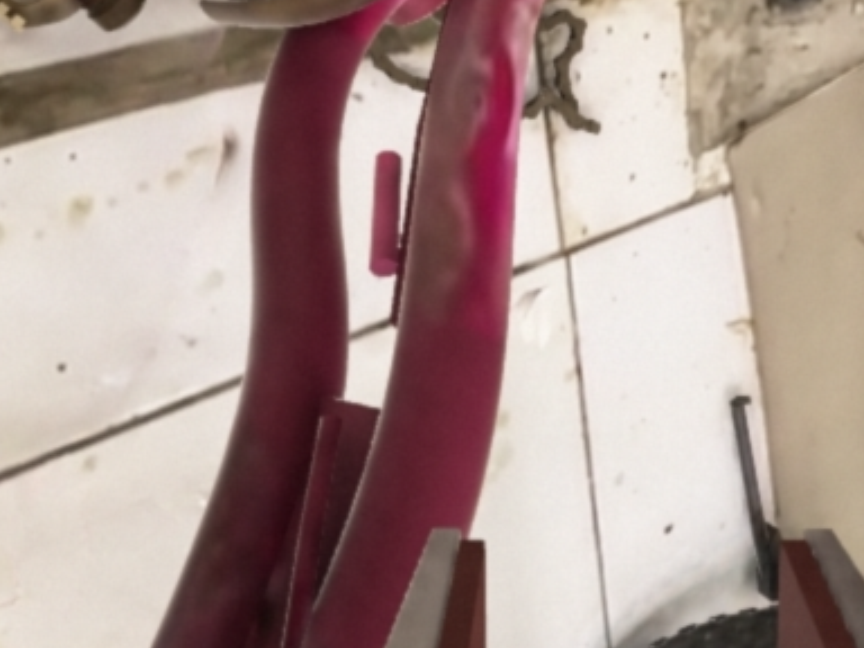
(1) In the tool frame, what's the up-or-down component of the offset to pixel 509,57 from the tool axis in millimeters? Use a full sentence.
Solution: Seen from the wrist camera, pixel 509,57 sits off the gripper axis vertically, at 57mm up.
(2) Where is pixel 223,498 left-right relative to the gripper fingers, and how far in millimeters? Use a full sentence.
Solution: The off-center distance of pixel 223,498 from the gripper centerline is 112mm left.
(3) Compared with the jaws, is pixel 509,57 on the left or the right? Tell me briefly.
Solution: Relative to the gripper, pixel 509,57 is on the left.
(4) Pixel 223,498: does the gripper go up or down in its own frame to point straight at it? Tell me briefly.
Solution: The gripper should go down.
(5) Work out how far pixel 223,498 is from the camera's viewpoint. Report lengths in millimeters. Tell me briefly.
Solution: Pixel 223,498 is at a depth of 394mm.
